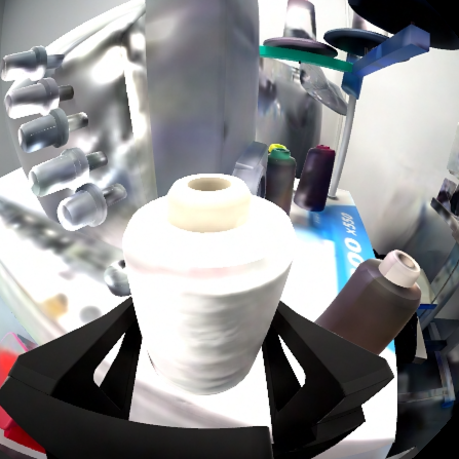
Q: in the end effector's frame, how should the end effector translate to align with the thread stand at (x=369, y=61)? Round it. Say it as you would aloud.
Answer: Right twenty-four centimetres / up twenty-two centimetres
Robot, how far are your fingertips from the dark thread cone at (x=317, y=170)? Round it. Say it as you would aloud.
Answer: Thirty-three centimetres
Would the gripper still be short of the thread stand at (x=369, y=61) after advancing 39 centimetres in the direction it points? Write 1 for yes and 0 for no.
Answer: 0
